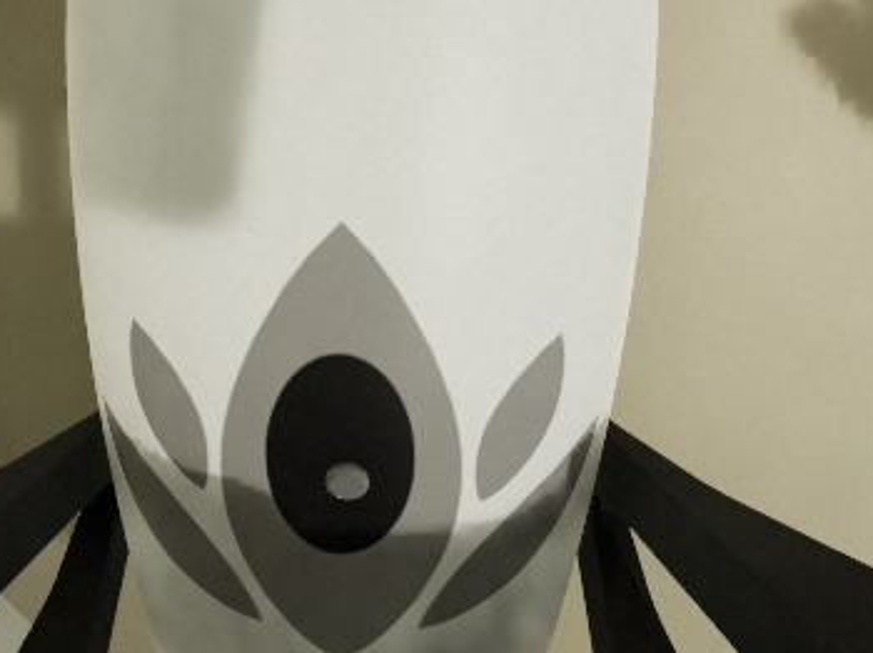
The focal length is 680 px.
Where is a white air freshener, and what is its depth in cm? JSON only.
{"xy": [375, 644], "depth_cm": 7.4}
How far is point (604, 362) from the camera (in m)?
0.073
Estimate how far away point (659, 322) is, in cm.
15.4
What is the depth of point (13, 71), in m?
0.157
